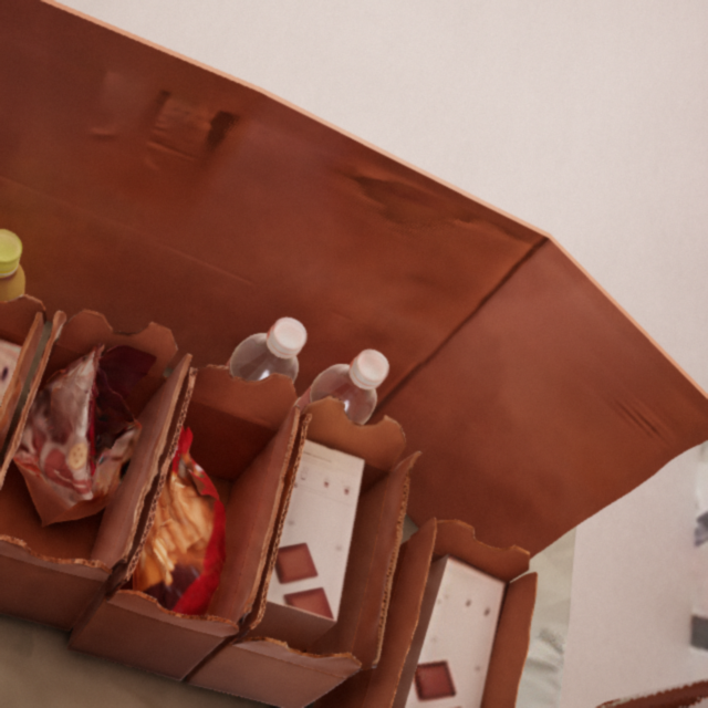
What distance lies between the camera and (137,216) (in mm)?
1091

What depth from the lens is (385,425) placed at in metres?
1.147

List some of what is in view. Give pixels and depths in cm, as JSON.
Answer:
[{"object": "red pouch", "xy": [59, 475], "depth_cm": 108.4}]

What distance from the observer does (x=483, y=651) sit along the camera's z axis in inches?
44.27

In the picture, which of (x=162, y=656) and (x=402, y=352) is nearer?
(x=162, y=656)

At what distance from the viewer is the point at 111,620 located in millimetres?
1041

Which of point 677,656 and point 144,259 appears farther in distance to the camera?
point 677,656

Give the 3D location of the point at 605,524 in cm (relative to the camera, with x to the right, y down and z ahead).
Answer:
(42.9, 29.1, 207.6)

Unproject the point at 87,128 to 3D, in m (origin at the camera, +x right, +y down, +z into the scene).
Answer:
(-0.219, -0.185, 1.004)

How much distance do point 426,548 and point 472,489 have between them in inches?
5.83

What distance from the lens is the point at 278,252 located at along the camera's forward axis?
1.094 metres

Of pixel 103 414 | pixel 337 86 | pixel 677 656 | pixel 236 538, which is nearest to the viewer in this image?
pixel 103 414

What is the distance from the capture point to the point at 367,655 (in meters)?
1.041

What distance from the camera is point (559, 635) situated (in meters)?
1.340

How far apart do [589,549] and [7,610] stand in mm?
1180

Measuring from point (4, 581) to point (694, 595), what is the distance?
1380 mm

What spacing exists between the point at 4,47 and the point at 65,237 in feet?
0.768

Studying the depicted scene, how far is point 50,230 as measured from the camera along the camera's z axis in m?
1.131
